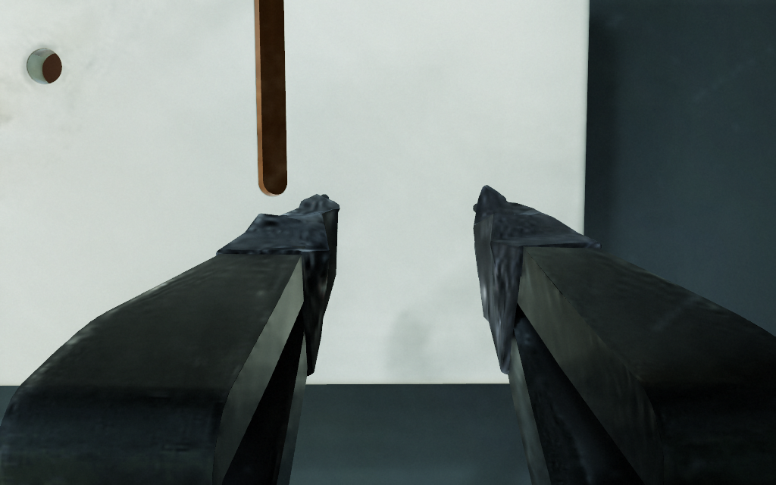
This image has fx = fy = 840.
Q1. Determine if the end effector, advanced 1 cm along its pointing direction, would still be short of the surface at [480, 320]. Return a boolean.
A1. True

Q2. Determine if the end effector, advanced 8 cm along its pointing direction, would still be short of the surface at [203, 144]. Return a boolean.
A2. False

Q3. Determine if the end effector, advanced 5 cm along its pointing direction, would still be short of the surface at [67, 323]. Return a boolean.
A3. False

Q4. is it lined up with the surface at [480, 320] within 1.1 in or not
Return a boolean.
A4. False

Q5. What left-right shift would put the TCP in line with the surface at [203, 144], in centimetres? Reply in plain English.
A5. The side-to-side move that centers the gripper on the surface at [203, 144] is 4.5 cm left.

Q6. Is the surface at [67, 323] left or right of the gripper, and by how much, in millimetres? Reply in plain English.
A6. The lateral move that lines the hand up with the surface at [67, 323] is 80 mm left.

